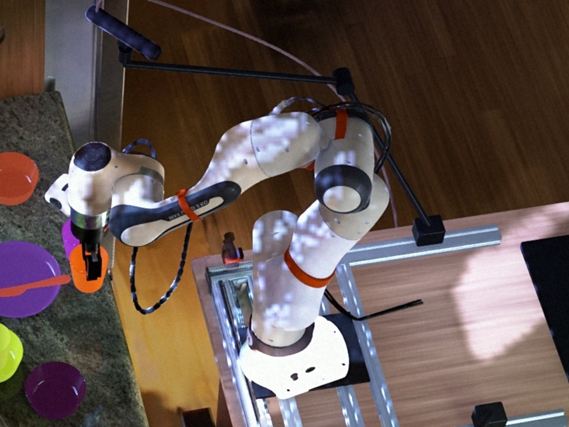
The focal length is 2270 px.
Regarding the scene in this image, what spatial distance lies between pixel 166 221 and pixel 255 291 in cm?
37.4

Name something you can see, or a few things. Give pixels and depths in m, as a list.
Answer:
- purple bowl (61, 380): 4.516 m
- red-orange bowl (2, 177): 4.792 m

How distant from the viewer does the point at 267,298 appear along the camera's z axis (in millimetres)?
4342

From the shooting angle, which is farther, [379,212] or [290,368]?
[290,368]

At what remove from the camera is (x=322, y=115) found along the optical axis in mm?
4198

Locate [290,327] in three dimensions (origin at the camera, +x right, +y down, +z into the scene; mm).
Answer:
(11, 217, 4338)

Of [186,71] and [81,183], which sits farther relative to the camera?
[186,71]

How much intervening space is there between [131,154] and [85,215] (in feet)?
0.48

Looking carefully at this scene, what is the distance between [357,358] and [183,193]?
72.5 centimetres

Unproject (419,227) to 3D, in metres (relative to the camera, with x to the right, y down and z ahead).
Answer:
(0.288, 0.031, 4.854)

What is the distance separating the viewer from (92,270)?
437.3 cm

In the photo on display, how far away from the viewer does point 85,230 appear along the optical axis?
14.187ft

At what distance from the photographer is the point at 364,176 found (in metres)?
4.10

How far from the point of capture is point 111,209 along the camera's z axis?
420.2 cm

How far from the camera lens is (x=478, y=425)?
14.653 feet

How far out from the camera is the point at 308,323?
14.253ft

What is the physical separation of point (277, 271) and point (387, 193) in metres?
0.27

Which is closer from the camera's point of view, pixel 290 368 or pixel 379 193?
pixel 379 193
